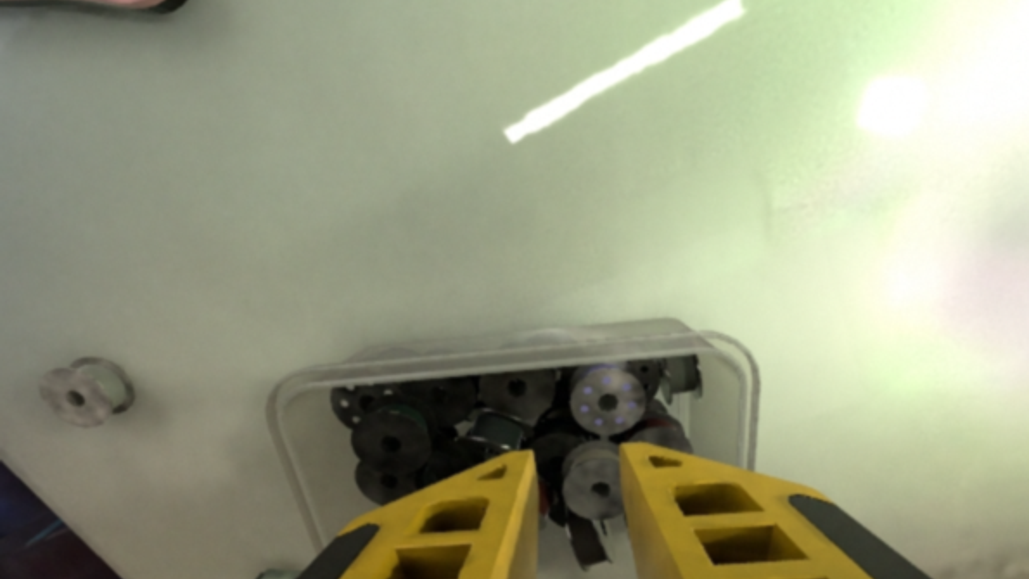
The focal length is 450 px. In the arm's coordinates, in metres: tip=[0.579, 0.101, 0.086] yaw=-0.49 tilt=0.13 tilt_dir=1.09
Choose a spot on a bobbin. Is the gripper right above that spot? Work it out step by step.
Bobbin: pixel (623, 389)
Going straight down, the gripper lands at: (573, 401)
Offset right in the image ≈ 0.014 m
Offset up in the image ≈ 0.002 m
Image right, in the arm's axes = (cos(yaw), sin(yaw)) = (cos(-0.49), sin(-0.49)) = (0.882, -0.471)
Image up, in the arm's axes = (-sin(yaw), cos(yaw)) = (0.471, 0.882)
Move = offset right × image right + offset up × image up = 0.014 × (0.882, -0.471) + 0.002 × (0.471, 0.882) = (0.013, -0.005) m
New position = tip + move = (0.579, 0.101) + (0.013, -0.005) = (0.592, 0.096) m
Distance to move = √(0.013² + (-0.005)²) = 0.014 m
Lined up (within 0.02 m)? 0.014 < 0.02, so yes
